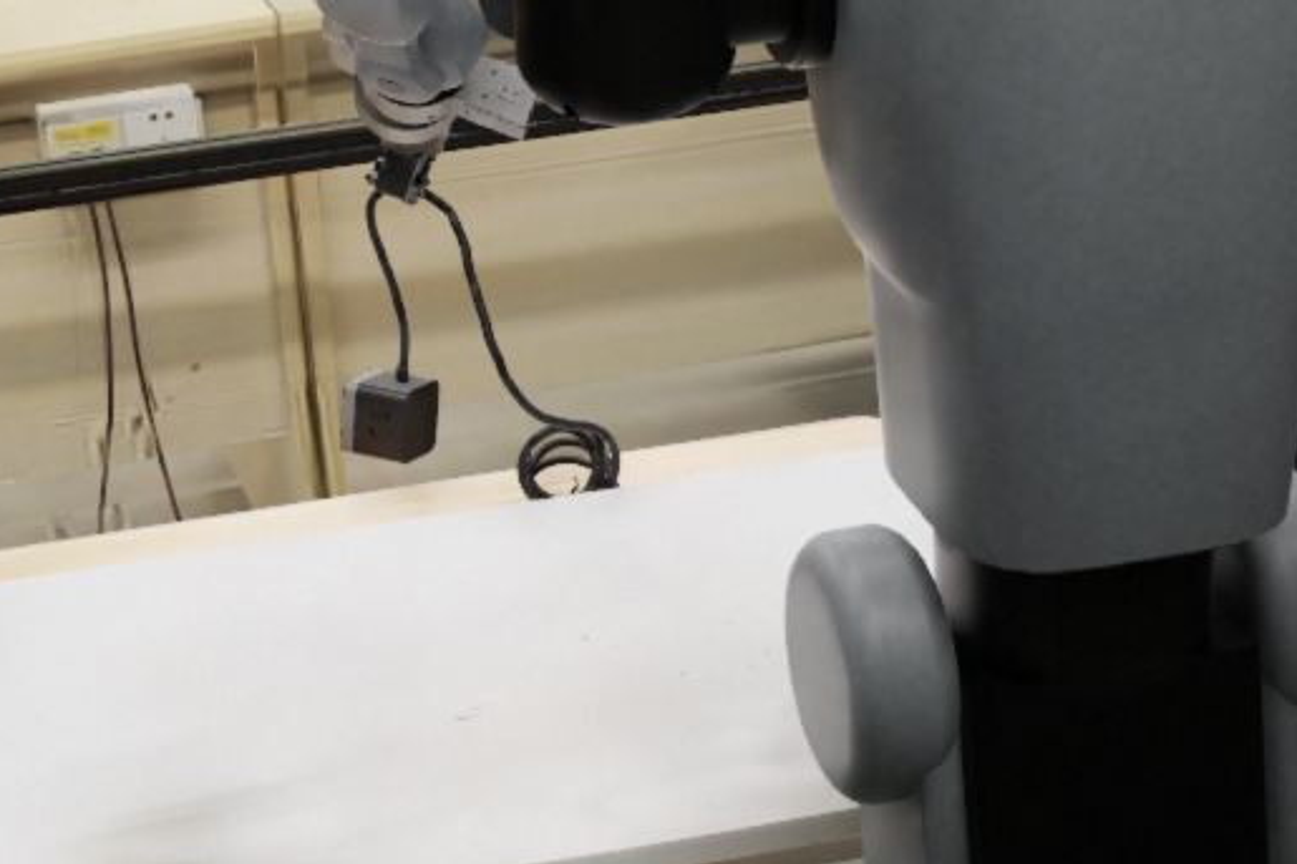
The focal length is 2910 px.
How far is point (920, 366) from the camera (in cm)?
138.3
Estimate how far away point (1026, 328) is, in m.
1.308
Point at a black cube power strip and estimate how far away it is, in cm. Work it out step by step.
Location: (399, 421)
Endpoints: (342, 410), (437, 417)
Apparent size = sqrt((437 - 342)^2 + (417 - 410)^2) = 95 px
Physical size ≈ 7.8 cm
Depth = focal length * physical size / apparent size = 2910 * 7.8 / 95 = 238.9 cm
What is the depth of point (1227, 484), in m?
1.368
